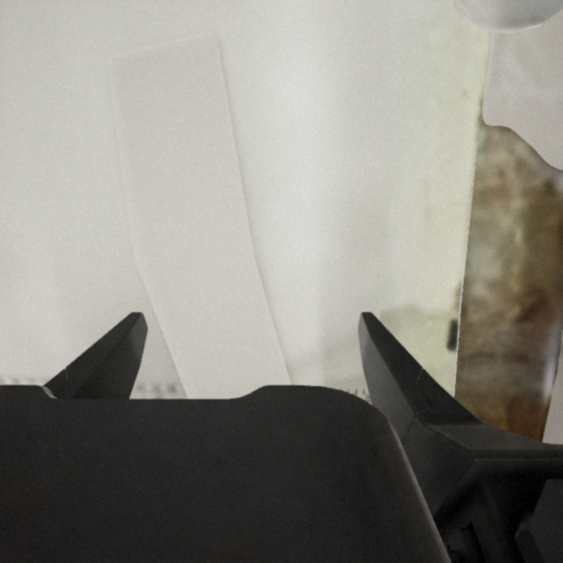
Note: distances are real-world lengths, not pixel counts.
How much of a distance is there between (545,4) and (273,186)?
160 millimetres

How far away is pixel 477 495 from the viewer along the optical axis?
0.077 metres

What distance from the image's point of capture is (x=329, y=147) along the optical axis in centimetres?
21.4

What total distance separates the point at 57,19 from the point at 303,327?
0.229 meters

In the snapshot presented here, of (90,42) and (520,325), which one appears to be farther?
(520,325)

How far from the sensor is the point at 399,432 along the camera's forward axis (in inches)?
4.25

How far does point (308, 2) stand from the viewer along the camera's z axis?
0.202m

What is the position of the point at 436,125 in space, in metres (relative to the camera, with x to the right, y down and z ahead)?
(0.092, -0.093, 0.212)

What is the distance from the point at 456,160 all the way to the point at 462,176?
0.033 ft

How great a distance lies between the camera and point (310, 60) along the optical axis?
20.6 centimetres

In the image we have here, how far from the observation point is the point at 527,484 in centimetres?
7.6

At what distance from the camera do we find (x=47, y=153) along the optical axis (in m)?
0.212

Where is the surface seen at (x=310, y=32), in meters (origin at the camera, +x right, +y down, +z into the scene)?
(0.016, -0.142, 0.204)

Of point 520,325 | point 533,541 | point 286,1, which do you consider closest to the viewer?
point 533,541

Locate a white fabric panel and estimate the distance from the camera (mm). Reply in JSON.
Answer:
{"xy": [239, 340], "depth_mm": 229}

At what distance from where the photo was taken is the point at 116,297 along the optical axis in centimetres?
22.6

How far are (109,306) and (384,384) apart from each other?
181 mm

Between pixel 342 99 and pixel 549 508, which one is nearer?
pixel 549 508
